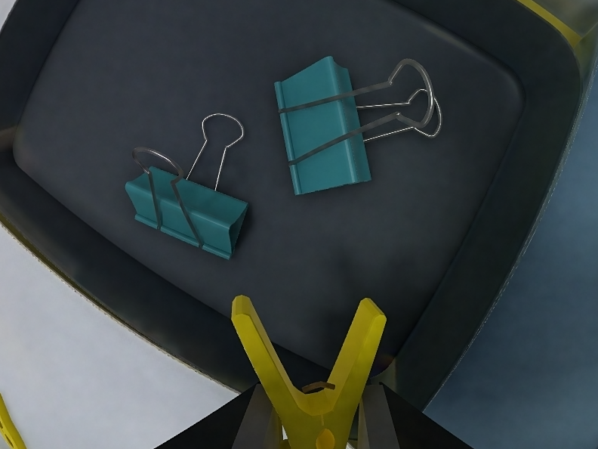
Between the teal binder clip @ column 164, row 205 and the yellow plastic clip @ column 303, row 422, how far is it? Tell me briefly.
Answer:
Approximately 99 mm.
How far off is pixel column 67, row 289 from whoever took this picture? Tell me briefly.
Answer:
170 mm.
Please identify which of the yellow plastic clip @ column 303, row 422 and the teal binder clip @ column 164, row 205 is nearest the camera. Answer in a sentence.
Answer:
The yellow plastic clip is nearer.
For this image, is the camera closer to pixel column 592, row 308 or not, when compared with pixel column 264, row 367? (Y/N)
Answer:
N
